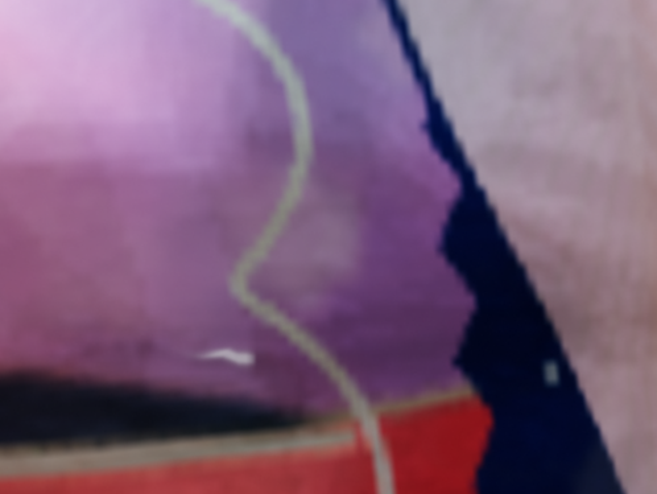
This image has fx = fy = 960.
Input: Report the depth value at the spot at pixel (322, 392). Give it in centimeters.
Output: It's 5.3 cm away.
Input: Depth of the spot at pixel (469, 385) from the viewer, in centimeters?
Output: I'd say 5.3 cm.
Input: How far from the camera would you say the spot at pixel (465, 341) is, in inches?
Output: Close to 2.1 in.
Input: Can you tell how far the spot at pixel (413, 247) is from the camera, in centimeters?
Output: That's 5.1 cm.
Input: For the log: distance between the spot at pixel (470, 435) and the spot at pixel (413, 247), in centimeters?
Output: That's roughly 1.1 cm.
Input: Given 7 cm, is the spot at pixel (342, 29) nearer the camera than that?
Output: Yes.
